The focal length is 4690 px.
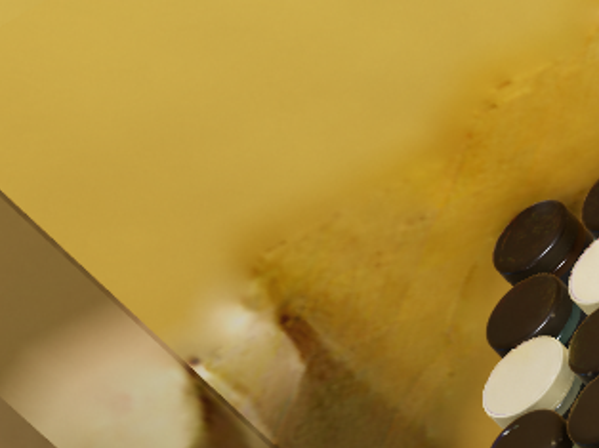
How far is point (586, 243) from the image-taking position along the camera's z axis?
3.381 meters

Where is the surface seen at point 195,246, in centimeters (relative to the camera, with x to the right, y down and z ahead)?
(-7.7, 1.7, 348.1)

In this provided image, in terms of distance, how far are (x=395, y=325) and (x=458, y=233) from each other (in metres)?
0.107

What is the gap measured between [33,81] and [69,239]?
155mm

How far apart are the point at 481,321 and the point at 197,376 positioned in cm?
22.8

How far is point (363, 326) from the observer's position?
3521 mm

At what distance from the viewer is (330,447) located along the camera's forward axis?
361.1cm

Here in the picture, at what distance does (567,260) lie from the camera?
337.0cm

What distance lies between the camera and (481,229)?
3443 mm

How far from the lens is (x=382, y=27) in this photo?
332.1 centimetres

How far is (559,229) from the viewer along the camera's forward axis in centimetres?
336.6

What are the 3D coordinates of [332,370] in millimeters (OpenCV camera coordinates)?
(25, 111, 3555)

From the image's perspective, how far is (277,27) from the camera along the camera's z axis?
10.925 feet

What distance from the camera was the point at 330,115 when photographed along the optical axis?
338.1 centimetres

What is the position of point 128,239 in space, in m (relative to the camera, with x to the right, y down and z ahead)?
(-0.126, 0.011, 3.482)
